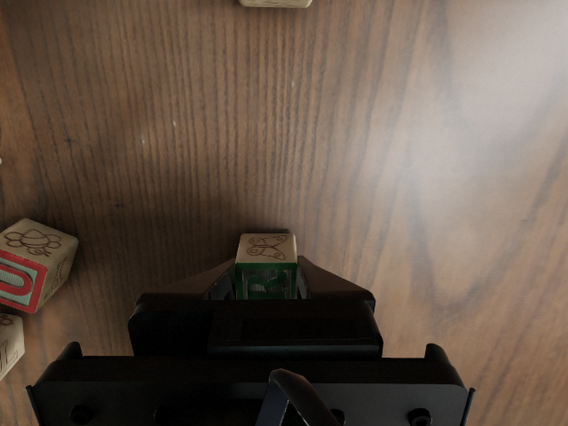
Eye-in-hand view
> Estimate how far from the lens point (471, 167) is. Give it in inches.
Approximately 7.3 in
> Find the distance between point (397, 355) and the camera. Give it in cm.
Approximately 23.4 cm
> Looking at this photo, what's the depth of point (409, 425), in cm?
Approximately 9.0 cm
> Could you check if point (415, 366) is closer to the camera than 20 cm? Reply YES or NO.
YES
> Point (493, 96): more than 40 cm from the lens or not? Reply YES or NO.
NO
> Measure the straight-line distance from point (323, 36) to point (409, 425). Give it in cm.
Approximately 14.8 cm
